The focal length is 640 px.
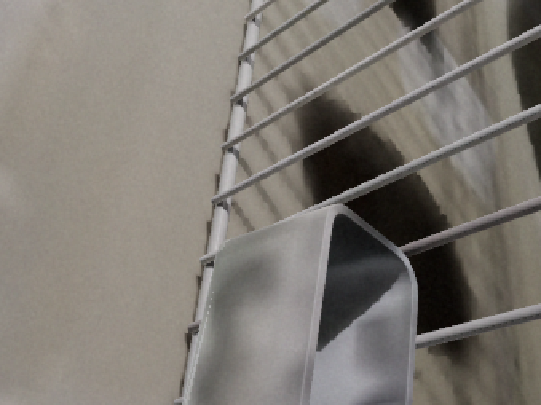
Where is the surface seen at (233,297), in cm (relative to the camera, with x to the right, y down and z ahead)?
(-0.8, 2.0, 13.6)

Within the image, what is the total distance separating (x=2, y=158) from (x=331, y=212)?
126 mm

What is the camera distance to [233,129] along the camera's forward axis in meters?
0.254

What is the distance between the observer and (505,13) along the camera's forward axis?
85.1 cm

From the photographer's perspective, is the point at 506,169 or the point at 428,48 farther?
the point at 506,169

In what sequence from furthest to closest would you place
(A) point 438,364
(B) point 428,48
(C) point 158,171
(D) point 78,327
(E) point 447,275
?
(B) point 428,48 > (E) point 447,275 > (A) point 438,364 > (C) point 158,171 > (D) point 78,327

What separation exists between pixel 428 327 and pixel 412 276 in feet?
0.843

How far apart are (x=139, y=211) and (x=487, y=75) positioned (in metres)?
0.538

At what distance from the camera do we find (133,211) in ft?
0.792

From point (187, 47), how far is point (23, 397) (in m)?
0.180

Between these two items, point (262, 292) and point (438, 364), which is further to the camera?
point (438, 364)

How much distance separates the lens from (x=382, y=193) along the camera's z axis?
40.3 cm

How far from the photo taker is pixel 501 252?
532mm

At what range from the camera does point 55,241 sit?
211mm

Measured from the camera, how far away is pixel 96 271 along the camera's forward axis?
21.9cm

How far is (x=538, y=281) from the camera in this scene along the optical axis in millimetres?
580

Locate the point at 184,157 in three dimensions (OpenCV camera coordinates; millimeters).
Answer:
(-37, -19, 274)

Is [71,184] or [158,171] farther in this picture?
[158,171]

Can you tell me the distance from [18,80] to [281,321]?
150mm

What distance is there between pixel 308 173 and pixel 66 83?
14.6 centimetres

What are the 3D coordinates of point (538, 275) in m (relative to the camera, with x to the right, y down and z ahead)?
(0.246, 0.067, 0.586)

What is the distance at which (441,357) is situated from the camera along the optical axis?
0.386m

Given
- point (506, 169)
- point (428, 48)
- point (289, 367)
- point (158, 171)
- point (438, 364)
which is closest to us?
point (289, 367)
